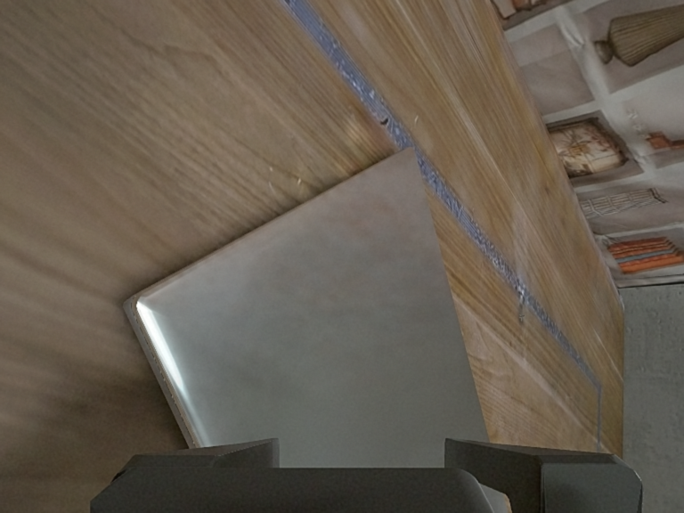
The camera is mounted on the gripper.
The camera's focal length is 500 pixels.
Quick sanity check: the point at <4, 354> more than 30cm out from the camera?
No.
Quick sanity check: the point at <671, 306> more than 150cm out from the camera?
No.
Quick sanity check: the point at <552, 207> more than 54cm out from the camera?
Yes.
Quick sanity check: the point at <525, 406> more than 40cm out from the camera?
Yes.
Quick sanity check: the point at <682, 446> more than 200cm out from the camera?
No.
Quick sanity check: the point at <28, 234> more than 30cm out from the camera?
No.
